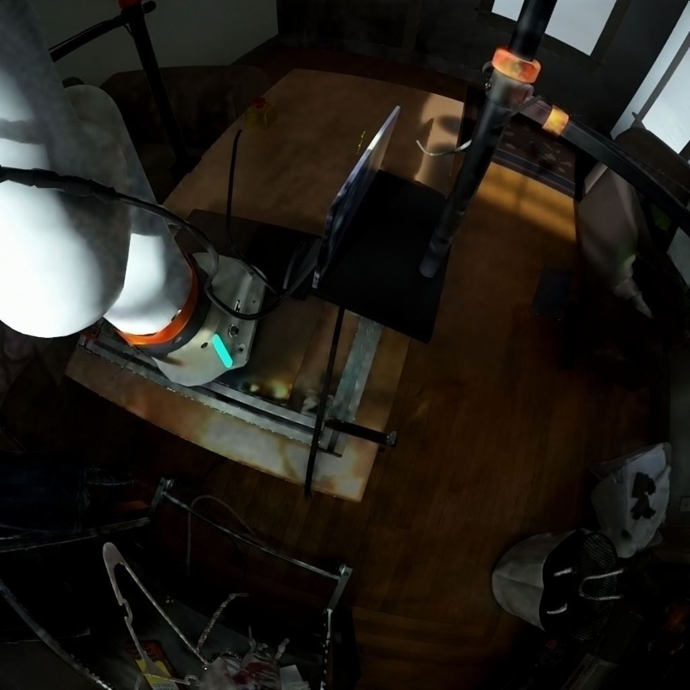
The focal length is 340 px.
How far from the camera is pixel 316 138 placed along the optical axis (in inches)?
29.60

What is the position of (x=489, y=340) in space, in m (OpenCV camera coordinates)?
(0.625, -0.019, 1.362)

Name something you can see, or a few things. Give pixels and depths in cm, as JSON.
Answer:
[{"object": "laptop", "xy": [360, 235], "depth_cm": 56.7}, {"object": "clothes rack", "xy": [323, 624], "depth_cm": 84.1}, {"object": "white coat hanger", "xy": [110, 549], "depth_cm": 38.6}, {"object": "white basket", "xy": [544, 581], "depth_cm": 73.4}]

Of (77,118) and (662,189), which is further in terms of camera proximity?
(662,189)

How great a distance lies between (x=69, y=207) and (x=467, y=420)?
133.2 cm

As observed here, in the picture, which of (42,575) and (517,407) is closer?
(42,575)

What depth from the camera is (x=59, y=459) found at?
0.449m

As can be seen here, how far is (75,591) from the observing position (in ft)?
1.793

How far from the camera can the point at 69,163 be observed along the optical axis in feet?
0.376

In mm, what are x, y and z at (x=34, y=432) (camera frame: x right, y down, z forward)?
(-951, 269, 690)

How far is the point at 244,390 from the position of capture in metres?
0.474

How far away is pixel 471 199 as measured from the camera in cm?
37.9

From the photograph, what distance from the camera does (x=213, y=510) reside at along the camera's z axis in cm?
107.6

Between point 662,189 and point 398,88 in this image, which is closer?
point 662,189

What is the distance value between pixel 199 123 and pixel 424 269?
1139 millimetres

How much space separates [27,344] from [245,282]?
0.871m

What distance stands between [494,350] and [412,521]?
780 mm

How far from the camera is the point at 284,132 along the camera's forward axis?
0.760 m
